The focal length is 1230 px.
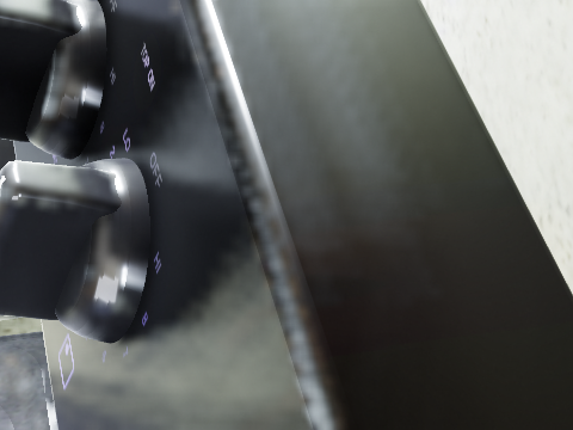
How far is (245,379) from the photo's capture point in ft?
0.864

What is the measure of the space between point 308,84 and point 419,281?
0.063 metres

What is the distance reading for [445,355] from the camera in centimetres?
24.5

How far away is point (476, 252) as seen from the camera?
0.265m

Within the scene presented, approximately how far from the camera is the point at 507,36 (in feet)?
1.504

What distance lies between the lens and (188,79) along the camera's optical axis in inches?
12.16

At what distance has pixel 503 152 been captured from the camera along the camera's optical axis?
1.546 ft

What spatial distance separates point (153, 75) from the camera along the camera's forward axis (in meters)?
0.331

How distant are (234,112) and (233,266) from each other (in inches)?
1.47

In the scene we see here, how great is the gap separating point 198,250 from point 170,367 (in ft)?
0.102

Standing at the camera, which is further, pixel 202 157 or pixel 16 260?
pixel 16 260

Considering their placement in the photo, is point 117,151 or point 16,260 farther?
point 117,151

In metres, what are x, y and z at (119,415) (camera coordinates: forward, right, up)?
(0.329, -0.045, -0.053)

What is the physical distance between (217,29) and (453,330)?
10.2 centimetres

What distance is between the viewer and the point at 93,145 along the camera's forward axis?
0.371 m

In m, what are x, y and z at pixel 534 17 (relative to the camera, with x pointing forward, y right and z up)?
(0.437, 0.087, 0.070)

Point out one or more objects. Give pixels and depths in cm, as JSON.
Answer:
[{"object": "stove knob", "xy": [6, 94], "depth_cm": 37.7}]

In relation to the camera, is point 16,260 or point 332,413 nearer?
point 332,413
